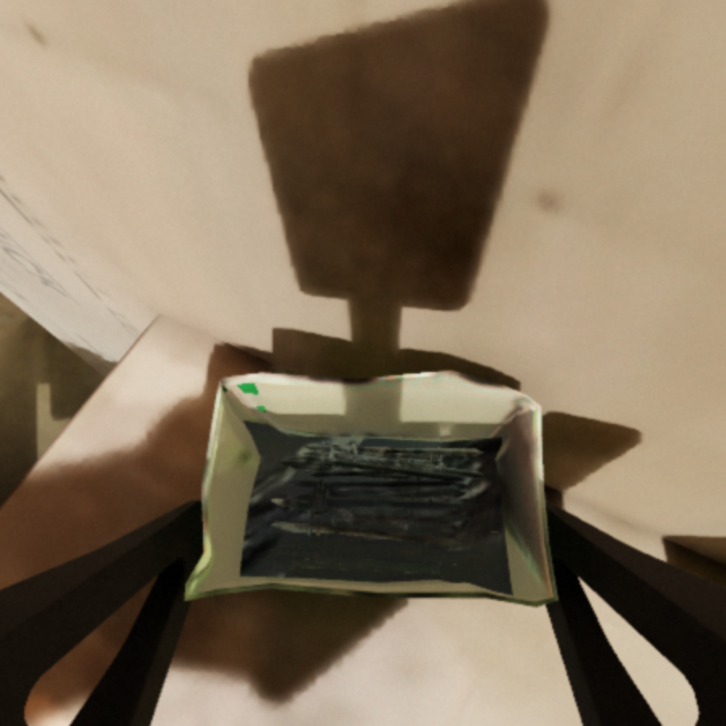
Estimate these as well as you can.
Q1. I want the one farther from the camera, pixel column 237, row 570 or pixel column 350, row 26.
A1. pixel column 237, row 570

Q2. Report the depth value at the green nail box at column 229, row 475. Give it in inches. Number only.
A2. 4.6

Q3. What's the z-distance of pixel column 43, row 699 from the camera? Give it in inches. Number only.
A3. 5.8

